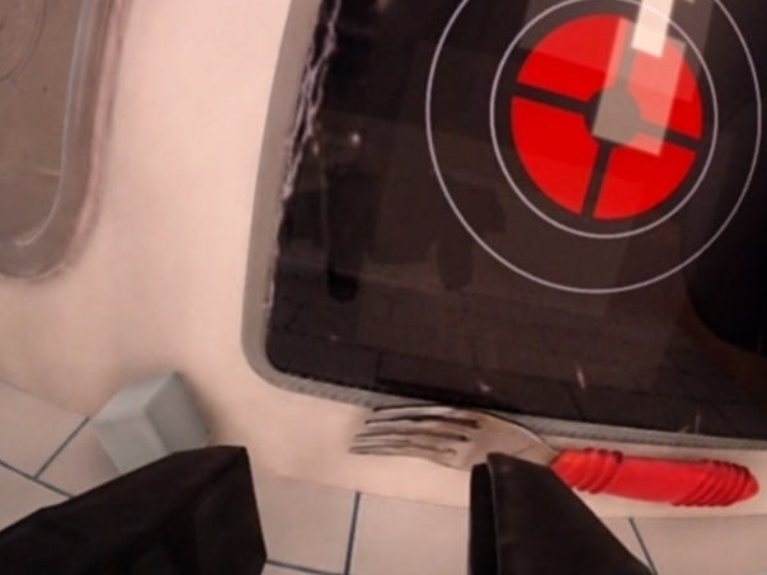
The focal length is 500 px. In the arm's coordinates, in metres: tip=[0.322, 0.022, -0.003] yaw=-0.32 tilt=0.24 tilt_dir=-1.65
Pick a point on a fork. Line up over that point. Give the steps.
Fork: pixel (645, 475)
Spot straight below the gripper: (383, 339)
Gap right in the image ≈ 0.078 m
Gap up in the image ≈ -0.047 m
Image right, in the arm's axes = (cos(yaw), sin(yaw)) = (cos(-0.32), sin(-0.32)) = (0.949, -0.315)
Image up, in the arm's axes = (-sin(yaw), cos(yaw)) = (0.315, 0.949)
Move = gap right × image right + gap up × image up = 0.078 × (0.949, -0.315) + (-0.047) × (0.315, 0.949) = (0.059, -0.069) m
New position = tip + move = (0.322, 0.022) + (0.059, -0.069) = (0.381, -0.047) m
Distance to move = √(0.059² + (-0.069)²) = 0.091 m
Already lined up (within 0.02 m)? 0.091 ≥ 0.02, so no
